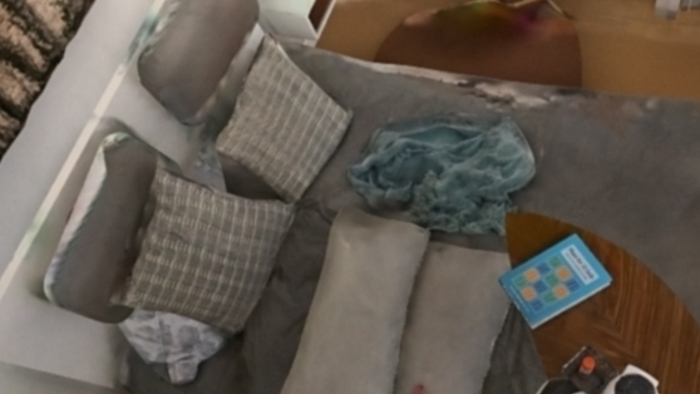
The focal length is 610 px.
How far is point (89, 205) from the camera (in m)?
1.942
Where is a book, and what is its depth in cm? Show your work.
Location: (567, 269)
Endpoints: (514, 304), (595, 257)
Apparent size = √((595 − 514)² + (304 − 257)²) = 94 px
Physical size ≈ 24.2 cm
Depth = focal length × physical size / apparent size = 610 × 24.2 / 94 = 157.0 cm
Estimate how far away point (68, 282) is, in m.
1.895
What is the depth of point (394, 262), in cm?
198.3
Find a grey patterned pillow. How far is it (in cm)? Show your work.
Location: (208, 252)
Endpoints: (144, 236), (270, 270)
Apparent size = √((270 − 144)² + (270 − 236)²) = 131 px
Physical size ≈ 43.8 cm
Depth = focal length × physical size / apparent size = 610 × 43.8 / 131 = 204.0 cm
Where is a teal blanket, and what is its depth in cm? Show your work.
Location: (456, 161)
Endpoints: (347, 173), (534, 176)
Apparent size = √((534 − 347)² + (176 − 173)²) = 187 px
Physical size ≈ 72.0 cm
Depth = focal length × physical size / apparent size = 610 × 72.0 / 187 = 234.9 cm
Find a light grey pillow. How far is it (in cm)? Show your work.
Location: (350, 335)
Endpoints: (308, 311), (402, 338)
Apparent size = √((402 − 308)² + (338 − 311)²) = 98 px
Physical size ≈ 32.9 cm
Depth = focal length × physical size / apparent size = 610 × 32.9 / 98 = 204.8 cm
